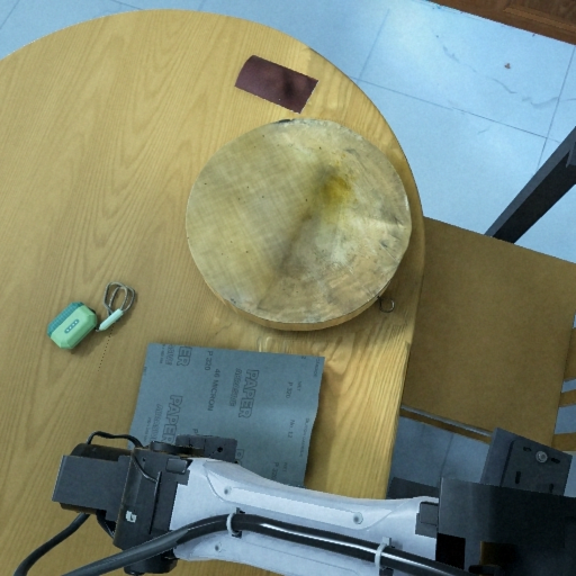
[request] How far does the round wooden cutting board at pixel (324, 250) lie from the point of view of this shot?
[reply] Somewhere near 28.6 inches.
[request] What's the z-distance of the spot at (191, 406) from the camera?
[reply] 27.6 inches or so.
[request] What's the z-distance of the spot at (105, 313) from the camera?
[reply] The spot at (105, 313) sits about 29.7 inches away.
